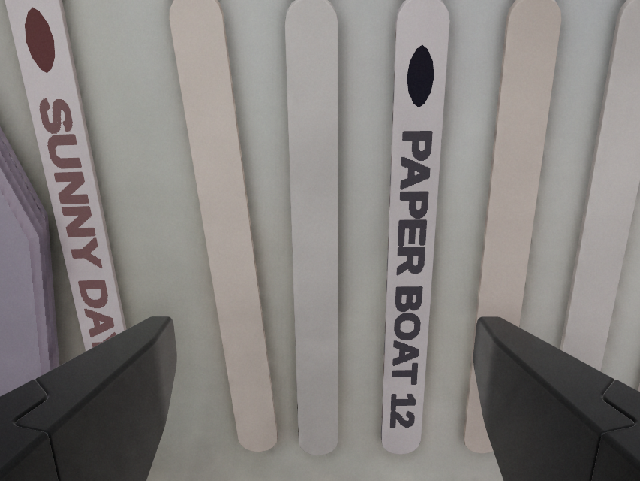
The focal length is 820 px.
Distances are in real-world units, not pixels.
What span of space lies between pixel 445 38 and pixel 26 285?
0.318 ft

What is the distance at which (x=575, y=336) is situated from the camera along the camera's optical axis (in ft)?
0.614

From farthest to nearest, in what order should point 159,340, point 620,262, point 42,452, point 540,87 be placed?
point 620,262 → point 540,87 → point 159,340 → point 42,452

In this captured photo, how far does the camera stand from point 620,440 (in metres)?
0.094

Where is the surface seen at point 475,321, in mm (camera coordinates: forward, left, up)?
(187, -35, -18)

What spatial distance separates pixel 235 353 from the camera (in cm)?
19.0

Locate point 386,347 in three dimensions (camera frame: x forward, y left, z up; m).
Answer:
(0.189, -0.015, -0.025)

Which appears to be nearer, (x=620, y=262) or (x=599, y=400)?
(x=599, y=400)

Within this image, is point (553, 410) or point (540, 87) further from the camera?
point (540, 87)

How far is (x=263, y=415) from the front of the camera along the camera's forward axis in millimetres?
199

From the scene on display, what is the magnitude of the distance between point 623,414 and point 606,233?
0.256 feet

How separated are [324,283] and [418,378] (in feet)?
0.113

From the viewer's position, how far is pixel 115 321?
0.185 m

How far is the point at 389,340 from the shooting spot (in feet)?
0.616

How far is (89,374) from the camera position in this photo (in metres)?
0.117

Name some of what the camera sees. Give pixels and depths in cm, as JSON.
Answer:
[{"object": "loose stick", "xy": [90, 237], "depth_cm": 17.4}]

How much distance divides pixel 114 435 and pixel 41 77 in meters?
0.074

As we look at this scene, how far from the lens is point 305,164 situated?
165mm
